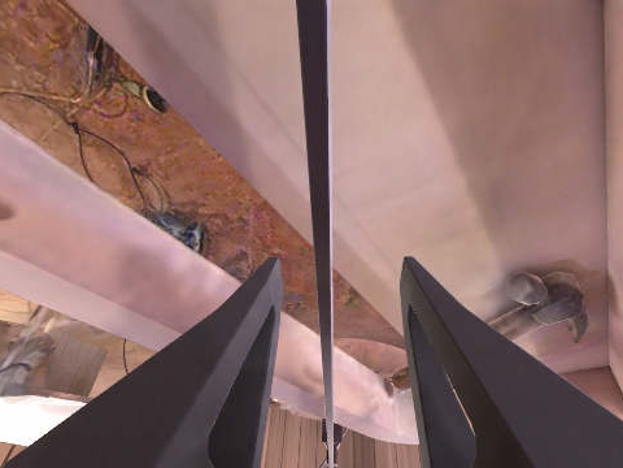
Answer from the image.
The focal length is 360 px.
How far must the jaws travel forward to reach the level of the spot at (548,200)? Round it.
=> 15 cm.
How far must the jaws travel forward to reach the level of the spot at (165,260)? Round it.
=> 14 cm.
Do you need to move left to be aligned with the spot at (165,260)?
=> Yes.
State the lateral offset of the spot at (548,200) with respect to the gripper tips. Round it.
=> 16 cm right.
